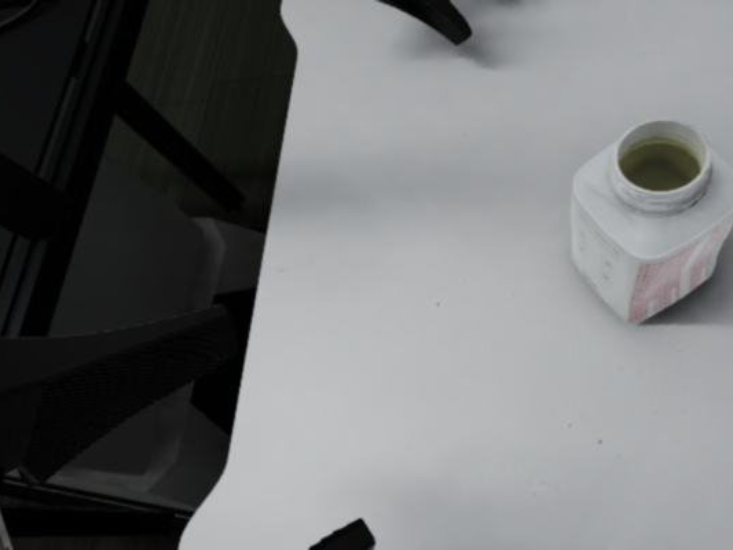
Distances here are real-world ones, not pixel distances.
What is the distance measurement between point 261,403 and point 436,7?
27.5 centimetres

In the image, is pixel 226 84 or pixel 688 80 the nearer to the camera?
pixel 688 80

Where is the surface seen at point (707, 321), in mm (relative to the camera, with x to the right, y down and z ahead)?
(183, 25, 354)

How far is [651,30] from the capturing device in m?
0.425

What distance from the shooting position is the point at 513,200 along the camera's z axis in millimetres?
412

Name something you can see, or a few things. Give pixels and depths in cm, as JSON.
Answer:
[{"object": "yogurt drink bottle", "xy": [641, 184], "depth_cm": 32.8}]

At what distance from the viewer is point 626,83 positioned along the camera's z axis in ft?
1.369

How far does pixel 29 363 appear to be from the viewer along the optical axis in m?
0.157

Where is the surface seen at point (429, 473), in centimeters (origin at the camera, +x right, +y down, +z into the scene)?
(3.6, 11.3, 36.9)

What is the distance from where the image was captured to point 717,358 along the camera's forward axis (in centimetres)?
34.7

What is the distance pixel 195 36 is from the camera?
1.648 metres

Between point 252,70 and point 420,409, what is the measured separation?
1.331 meters

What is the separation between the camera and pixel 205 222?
3.496 feet

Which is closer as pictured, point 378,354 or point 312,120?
point 378,354

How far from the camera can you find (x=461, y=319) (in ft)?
1.296

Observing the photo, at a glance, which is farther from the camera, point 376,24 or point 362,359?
point 376,24

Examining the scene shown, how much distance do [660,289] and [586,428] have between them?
8.4cm

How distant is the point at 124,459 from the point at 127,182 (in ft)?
1.259
